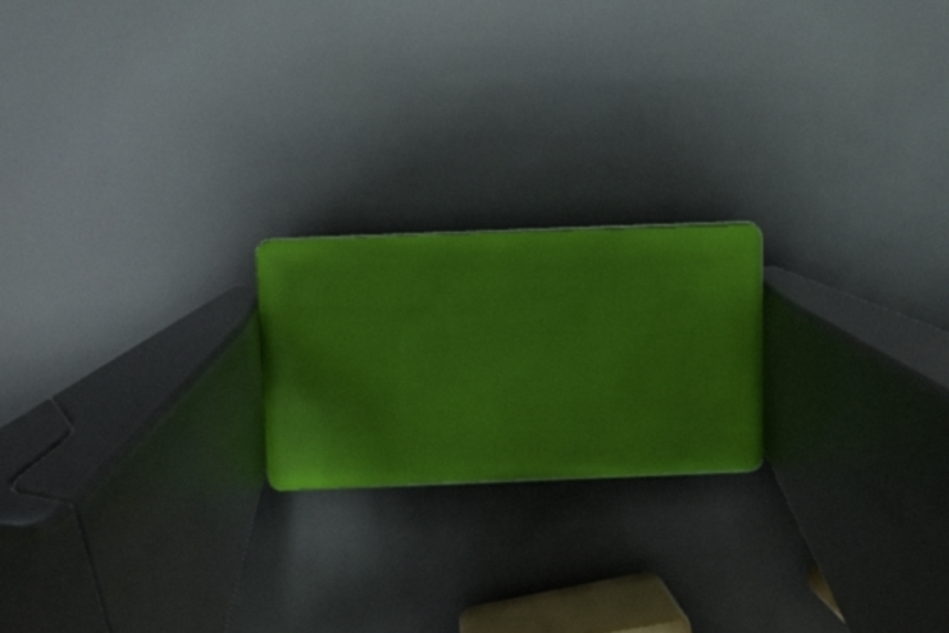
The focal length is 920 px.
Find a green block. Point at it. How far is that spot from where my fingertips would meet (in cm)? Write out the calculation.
Where the fingertips would meet: pixel (493, 318), depth ≈ 11.2 cm
Green block: pixel (667, 304), depth ≈ 10.0 cm
Ahead = object depth - fingertip depth = 10.0 - 11.2 = -1.2 cm
Right of the fingertips ≈ 1.8 cm
Down from the fingertips ≈ -0.2 cm
Total distance = sqrt(ahead^2 + right^2 + down^2) = sqrt((-1.2)^2 + 1.8^2 + (-0.2)^2) = 2.2 cm
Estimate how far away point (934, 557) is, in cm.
7.5
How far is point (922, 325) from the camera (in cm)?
8.7
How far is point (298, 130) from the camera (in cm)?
11.4
